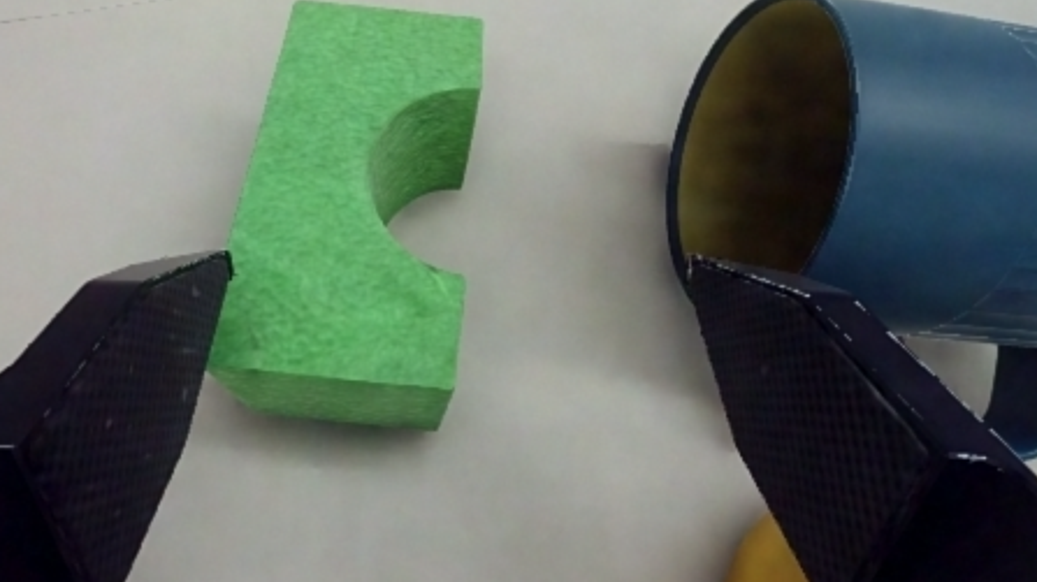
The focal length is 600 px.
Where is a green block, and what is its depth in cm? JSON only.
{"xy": [383, 89], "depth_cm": 14.6}
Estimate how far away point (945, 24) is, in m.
0.124
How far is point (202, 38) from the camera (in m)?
0.213
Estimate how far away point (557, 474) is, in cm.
15.3
